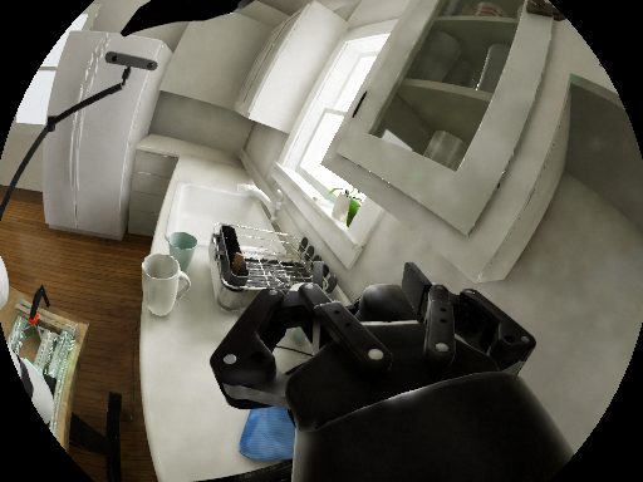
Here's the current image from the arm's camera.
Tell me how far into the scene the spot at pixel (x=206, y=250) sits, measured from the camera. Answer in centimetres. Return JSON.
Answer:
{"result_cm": 78.6}
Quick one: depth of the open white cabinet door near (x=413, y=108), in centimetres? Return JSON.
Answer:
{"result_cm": 29.3}
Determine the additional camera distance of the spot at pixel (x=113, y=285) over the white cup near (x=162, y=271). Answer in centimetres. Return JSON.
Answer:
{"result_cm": 72.0}
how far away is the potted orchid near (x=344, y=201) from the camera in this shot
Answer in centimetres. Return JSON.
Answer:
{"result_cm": 85.1}
